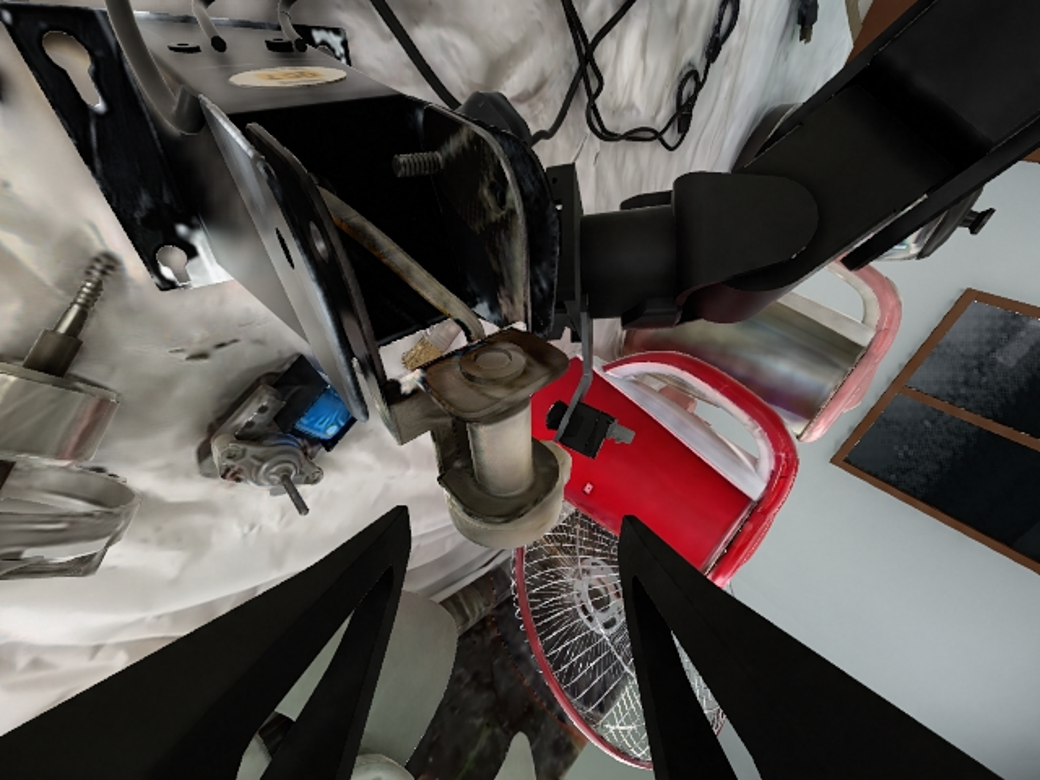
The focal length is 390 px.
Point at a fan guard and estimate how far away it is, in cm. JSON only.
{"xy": [528, 624], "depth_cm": 44.3}
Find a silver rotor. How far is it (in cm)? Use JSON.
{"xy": [41, 450], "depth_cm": 13.6}
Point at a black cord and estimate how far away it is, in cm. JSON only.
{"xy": [717, 43], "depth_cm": 35.3}
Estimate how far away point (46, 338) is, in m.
0.15
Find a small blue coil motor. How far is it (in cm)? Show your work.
Pixel: (267, 429)
Endpoints: (254, 485), (316, 368)
Apparent size = sqrt((316 - 254)^2 + (485 - 368)^2) = 132 px
Actual size: about 7.4 cm
Depth = focal length * actual size / apparent size = 390 * 7.4 / 132 = 21.9 cm
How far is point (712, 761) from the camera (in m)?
0.07
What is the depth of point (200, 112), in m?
0.09
